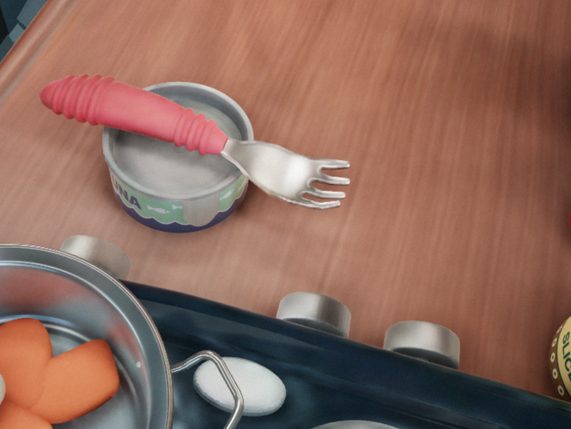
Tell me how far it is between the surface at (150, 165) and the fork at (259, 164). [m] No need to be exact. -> approx. 0.05 m
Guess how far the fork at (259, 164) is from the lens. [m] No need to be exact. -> approx. 0.28 m
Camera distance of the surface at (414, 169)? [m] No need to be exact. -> approx. 0.34 m
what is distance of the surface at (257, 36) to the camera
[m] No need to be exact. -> approx. 0.38 m
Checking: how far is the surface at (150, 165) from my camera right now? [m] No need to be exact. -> approx. 0.30 m
